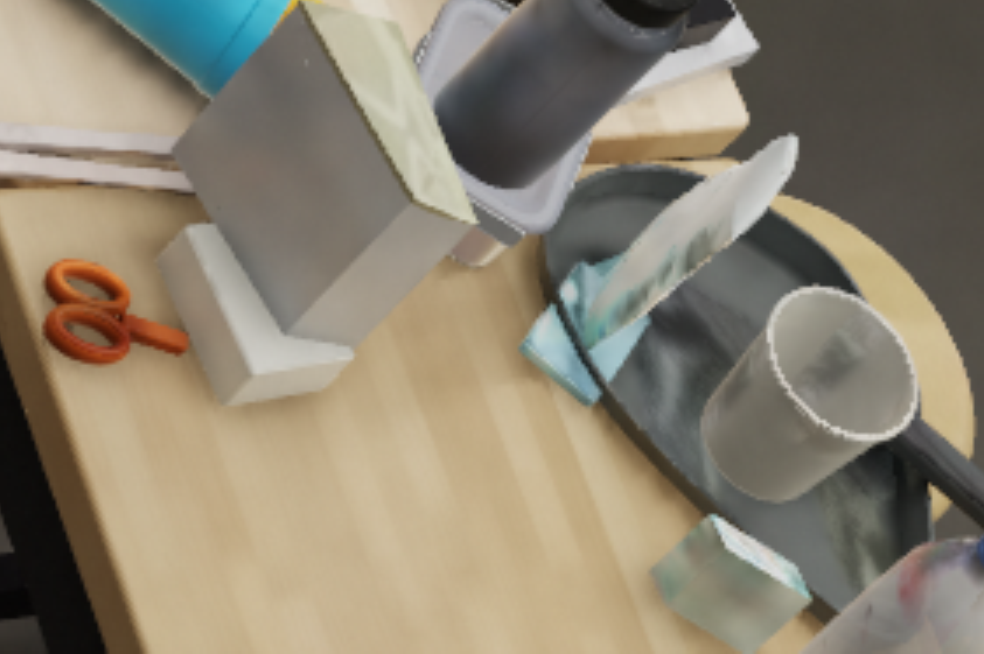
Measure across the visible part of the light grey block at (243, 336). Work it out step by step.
Real span ≈ 12.2 cm
Opposite edges: (157, 259), (304, 391)
Span in pixels = sqrt((304 - 157)^2 + (391 - 259)^2) = 198 px
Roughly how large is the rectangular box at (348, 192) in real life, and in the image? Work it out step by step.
Real span ≈ 17.4 cm
Opposite edges: (259, 47), (409, 290)
Span in pixels = sqrt((409 - 259)^2 + (290 - 47)^2) = 286 px
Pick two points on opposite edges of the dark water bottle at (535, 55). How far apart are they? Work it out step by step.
Real span ≈ 8.7 cm
Opposite edges: (500, 22), (601, 118)
Span in pixels = sqrt((601 - 500)^2 + (118 - 22)^2) = 139 px
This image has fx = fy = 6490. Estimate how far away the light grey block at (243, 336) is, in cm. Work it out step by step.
Depth = focal length * real span / span in pixels = 6490 * 12.2 / 198 = 399.9 cm
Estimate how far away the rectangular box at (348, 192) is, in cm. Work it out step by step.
Depth = focal length * real span / span in pixels = 6490 * 17.4 / 286 = 394.8 cm
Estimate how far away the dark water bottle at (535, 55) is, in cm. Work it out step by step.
Depth = focal length * real span / span in pixels = 6490 * 8.7 / 139 = 406.2 cm
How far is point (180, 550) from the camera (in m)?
3.89
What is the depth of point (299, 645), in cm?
389.6
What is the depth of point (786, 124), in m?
5.83
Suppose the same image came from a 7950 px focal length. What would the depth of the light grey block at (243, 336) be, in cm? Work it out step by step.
Depth = focal length * real span / span in pixels = 7950 * 12.2 / 198 = 489.8 cm
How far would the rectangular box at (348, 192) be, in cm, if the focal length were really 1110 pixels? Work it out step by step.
Depth = focal length * real span / span in pixels = 1110 * 17.4 / 286 = 67.5 cm
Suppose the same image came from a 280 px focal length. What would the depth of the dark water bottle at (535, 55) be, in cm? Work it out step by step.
Depth = focal length * real span / span in pixels = 280 * 8.7 / 139 = 17.5 cm
